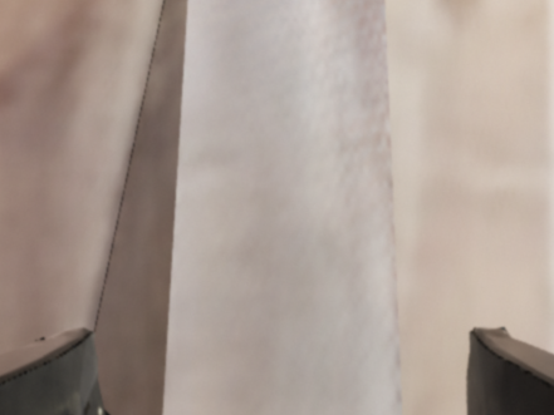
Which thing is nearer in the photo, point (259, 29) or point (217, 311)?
point (217, 311)

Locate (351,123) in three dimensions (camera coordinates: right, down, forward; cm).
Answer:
(1.4, -1.6, 14.0)

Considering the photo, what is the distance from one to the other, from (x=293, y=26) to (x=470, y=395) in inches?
3.19

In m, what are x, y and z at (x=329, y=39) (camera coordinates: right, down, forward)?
(0.011, -0.033, 0.147)

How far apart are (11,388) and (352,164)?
0.077 m

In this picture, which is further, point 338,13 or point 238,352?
point 338,13

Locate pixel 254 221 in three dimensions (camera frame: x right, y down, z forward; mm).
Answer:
(-4, 3, 134)

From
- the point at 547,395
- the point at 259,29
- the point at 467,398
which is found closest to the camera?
the point at 547,395

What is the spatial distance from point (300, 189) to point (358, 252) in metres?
0.016

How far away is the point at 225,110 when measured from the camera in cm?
14.2

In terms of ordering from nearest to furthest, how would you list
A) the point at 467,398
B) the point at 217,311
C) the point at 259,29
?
the point at 467,398 → the point at 217,311 → the point at 259,29

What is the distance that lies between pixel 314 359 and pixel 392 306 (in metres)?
0.016

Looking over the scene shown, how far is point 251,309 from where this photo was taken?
0.128 meters

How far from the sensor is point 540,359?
84 millimetres

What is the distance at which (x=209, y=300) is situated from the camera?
0.129 metres

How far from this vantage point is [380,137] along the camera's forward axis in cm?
13.9

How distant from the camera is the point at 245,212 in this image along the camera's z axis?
0.440 feet

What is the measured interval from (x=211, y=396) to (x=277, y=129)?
5.1cm

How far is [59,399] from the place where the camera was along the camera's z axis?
0.091 meters

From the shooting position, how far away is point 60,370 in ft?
0.298

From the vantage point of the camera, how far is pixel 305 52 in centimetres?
14.6

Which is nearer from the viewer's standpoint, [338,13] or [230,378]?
[230,378]
